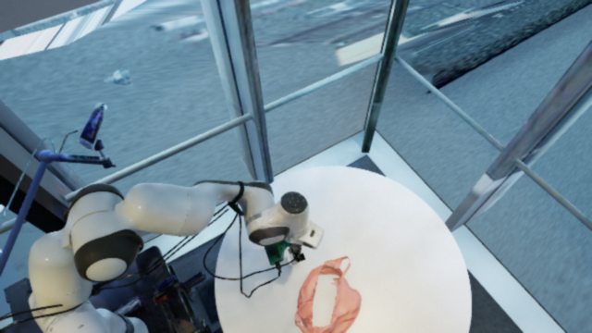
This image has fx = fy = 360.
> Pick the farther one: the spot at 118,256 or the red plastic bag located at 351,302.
the red plastic bag located at 351,302
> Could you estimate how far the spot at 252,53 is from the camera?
1.52 metres
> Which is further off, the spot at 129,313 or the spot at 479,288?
the spot at 479,288
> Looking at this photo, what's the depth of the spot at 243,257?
1.32 metres
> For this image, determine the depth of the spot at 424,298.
1.24 metres
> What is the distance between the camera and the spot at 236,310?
1.22 metres
